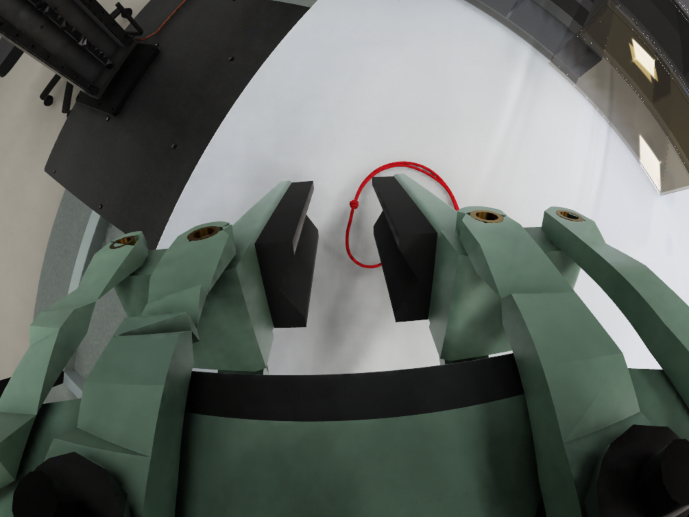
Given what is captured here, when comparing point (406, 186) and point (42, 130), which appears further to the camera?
point (42, 130)

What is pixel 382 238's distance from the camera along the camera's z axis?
0.303 ft

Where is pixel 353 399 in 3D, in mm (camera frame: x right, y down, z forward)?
(1, 12, 23)

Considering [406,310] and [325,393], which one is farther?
[406,310]

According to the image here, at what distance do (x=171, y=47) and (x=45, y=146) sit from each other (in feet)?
3.753

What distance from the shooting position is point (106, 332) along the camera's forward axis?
0.783m

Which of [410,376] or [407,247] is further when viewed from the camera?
[407,247]

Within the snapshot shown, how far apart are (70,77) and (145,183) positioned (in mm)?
269

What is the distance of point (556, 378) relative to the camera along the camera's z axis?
0.67 inches

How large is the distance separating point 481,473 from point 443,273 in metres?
0.040

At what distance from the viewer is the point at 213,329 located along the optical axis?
50 mm

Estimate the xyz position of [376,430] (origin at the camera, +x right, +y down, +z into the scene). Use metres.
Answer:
(0.002, 0.013, 0.020)

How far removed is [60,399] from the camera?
779mm

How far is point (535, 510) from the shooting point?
0.039 ft

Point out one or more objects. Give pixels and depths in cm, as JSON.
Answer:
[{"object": "red string bracelet", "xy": [353, 202], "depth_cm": 12.3}]

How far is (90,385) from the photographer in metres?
0.018

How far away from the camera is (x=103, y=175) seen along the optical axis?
41.7 centimetres
